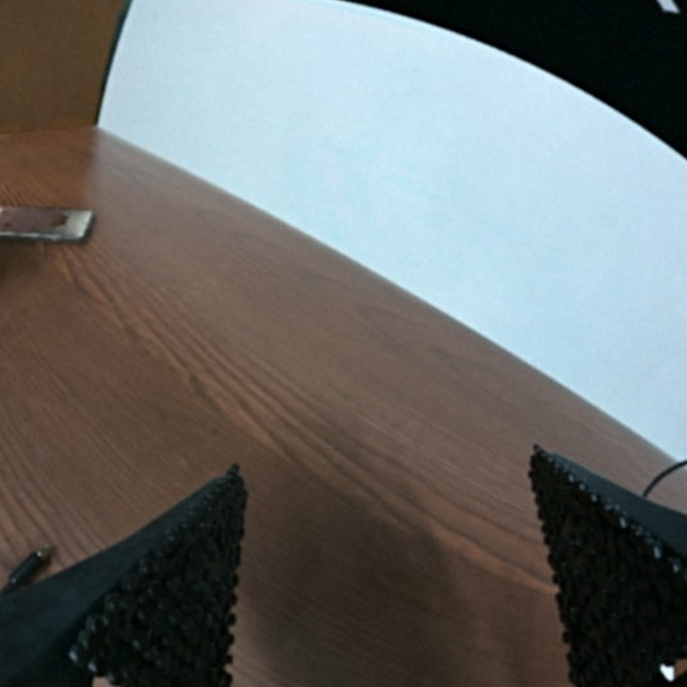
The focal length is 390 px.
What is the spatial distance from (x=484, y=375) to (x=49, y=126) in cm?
100.0

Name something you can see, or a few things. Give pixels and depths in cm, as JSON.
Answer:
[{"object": "phone", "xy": [29, 224], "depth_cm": 34.1}, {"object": "small black plug", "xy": [32, 568], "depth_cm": 13.4}]

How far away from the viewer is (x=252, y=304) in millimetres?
403

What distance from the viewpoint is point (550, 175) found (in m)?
0.423

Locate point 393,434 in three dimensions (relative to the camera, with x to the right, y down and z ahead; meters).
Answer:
(0.043, 0.078, 0.329)

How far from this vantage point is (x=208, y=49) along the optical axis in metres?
0.542

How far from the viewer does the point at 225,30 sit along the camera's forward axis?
20.27 inches

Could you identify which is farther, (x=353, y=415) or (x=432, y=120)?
(x=432, y=120)

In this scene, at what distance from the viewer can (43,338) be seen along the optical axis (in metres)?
0.257

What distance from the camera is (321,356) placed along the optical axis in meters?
0.378

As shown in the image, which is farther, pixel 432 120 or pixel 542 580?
pixel 432 120

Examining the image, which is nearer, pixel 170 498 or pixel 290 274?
pixel 170 498

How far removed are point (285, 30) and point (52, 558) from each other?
0.695 m

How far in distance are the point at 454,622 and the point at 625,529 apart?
219 mm

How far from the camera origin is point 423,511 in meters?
0.272

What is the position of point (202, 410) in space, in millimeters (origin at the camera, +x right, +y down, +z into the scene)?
(-104, 50, 275)

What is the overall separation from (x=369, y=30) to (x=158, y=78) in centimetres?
45.7

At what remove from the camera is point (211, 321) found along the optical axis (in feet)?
1.173
